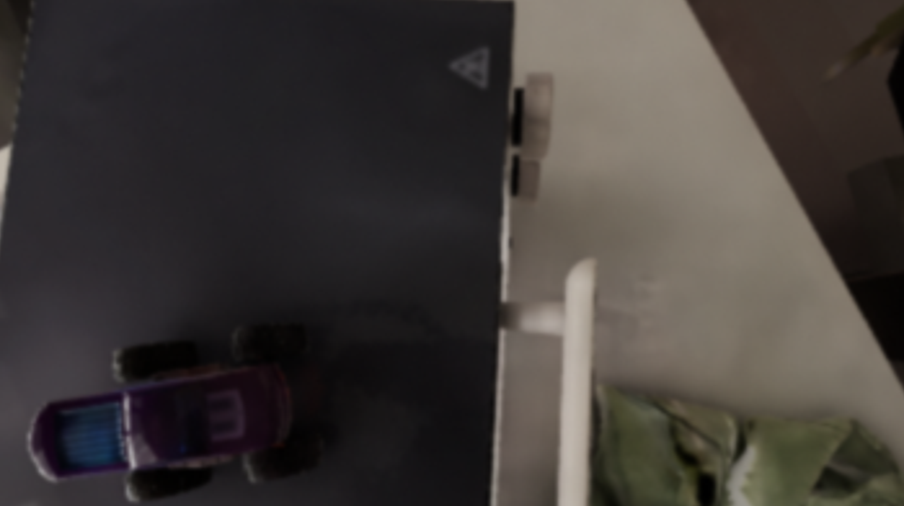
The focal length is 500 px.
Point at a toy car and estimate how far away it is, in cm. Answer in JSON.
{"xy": [192, 409], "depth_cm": 14.5}
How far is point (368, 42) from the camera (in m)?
0.204
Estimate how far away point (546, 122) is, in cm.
23.0
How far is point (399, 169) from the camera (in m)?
0.198
